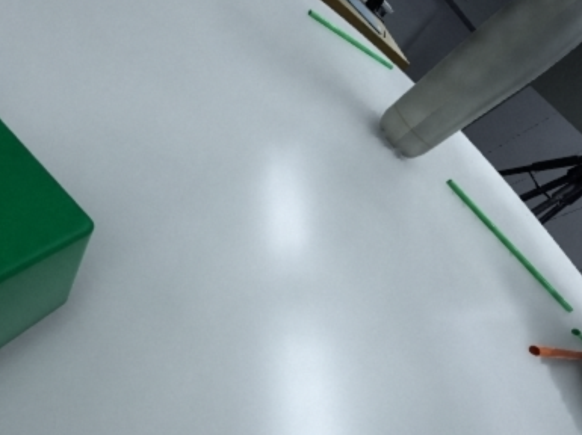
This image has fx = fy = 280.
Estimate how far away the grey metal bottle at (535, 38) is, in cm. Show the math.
Real span ≈ 6.4 cm
Edges: (509, 3), (554, 63)
Span in pixels = √((554 - 509)² + (63 - 3)²) = 75 px
Distance = focal length × real span / span in pixels = 280 × 6.4 / 75 = 23.9 cm
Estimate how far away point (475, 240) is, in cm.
32.1
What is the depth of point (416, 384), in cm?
14.4
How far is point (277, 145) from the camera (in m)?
0.186
